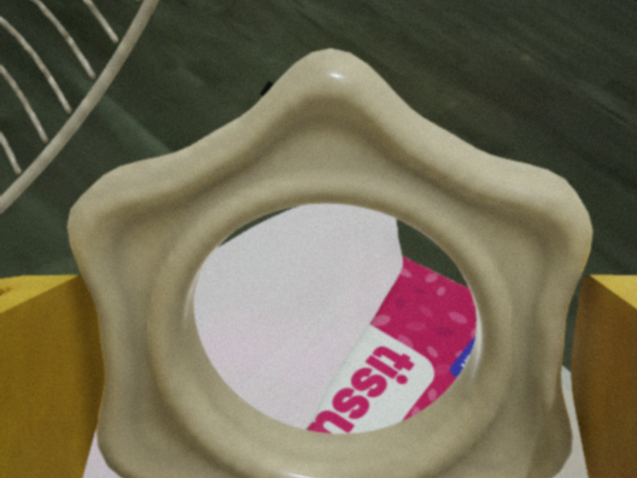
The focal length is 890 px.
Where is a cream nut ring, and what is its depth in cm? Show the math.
Pixel: (339, 126)
Edge pixels: (100, 333), (584, 265)
Size in the image = √((584 - 100)² + (333 - 265)²) = 489 px
Physical size ≈ 4.8 cm
Distance from the camera = focal length · physical size / size in the image = 890 · 4.8 / 489 = 8.7 cm
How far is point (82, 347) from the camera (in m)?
0.089
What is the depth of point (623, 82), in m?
1.768
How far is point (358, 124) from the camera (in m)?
0.082
